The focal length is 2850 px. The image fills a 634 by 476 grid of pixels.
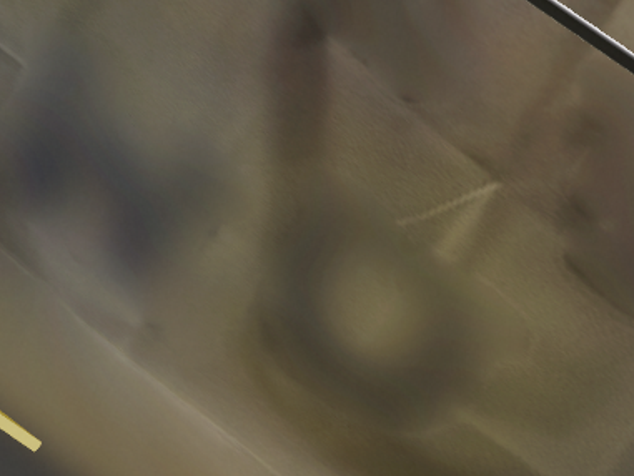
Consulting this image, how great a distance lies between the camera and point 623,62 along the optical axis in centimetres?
351.5

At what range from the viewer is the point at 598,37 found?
351.6 centimetres

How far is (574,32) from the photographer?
352.4 centimetres

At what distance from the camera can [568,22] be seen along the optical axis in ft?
11.549

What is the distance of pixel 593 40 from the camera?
351.8cm

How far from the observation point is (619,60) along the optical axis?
3.516 meters

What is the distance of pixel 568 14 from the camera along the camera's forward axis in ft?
11.551
